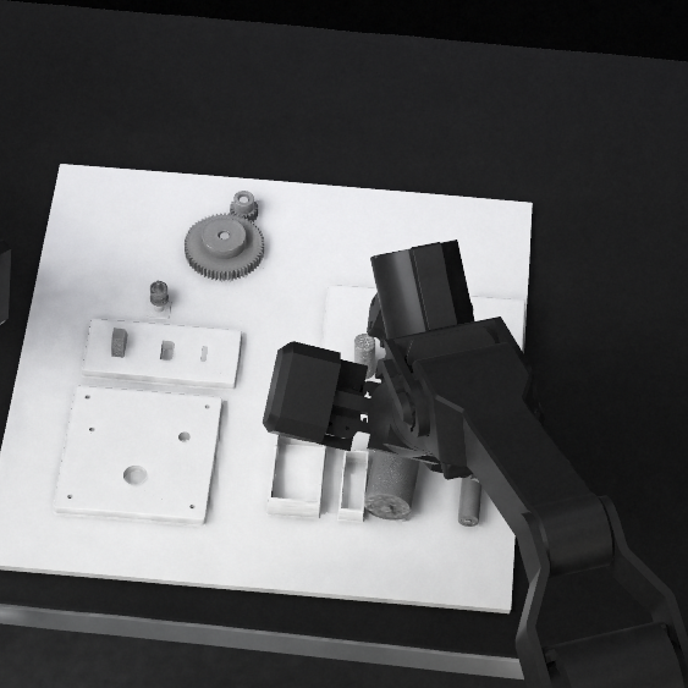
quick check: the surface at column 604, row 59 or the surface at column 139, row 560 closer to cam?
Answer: The surface at column 139, row 560.
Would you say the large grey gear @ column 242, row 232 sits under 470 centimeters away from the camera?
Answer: Yes.
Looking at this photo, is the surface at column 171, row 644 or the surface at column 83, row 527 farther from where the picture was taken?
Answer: The surface at column 171, row 644.
